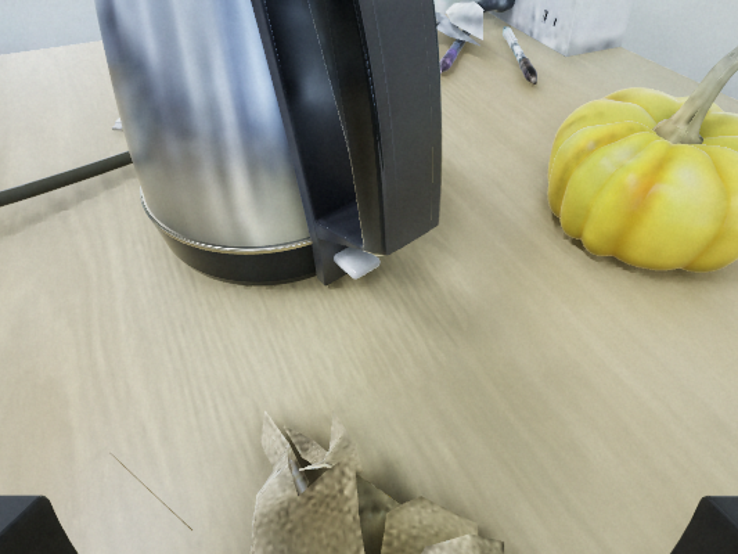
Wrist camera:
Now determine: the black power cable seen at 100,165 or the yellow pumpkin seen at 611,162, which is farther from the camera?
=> The black power cable is deeper.
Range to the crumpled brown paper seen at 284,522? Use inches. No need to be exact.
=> Roughly 5 inches from the viewpoint.
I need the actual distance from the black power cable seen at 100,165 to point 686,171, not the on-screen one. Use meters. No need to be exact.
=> Close to 0.34 meters.
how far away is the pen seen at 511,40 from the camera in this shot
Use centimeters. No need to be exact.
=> 46 centimeters, roughly.
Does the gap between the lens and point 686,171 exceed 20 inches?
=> No
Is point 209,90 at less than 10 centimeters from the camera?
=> No
